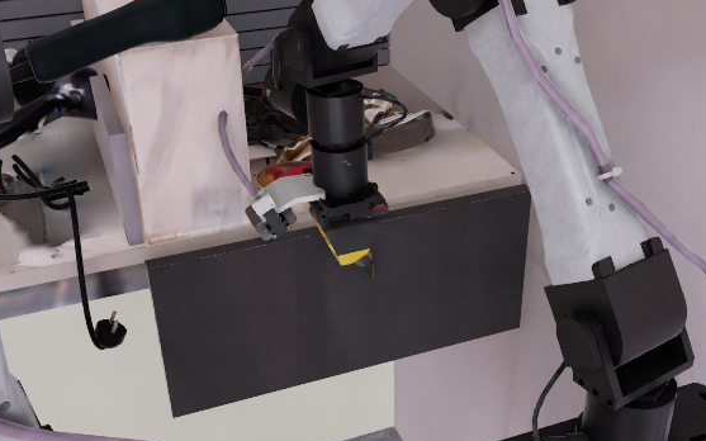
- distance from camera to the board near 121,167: 902 millimetres.
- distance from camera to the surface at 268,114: 1167 millimetres.
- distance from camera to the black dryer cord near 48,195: 877 millimetres.
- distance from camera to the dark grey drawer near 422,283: 1050 millimetres.
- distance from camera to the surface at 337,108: 845 millimetres.
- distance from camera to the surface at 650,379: 601 millimetres.
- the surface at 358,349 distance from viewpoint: 1061 millimetres.
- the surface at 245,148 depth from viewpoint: 931 millimetres.
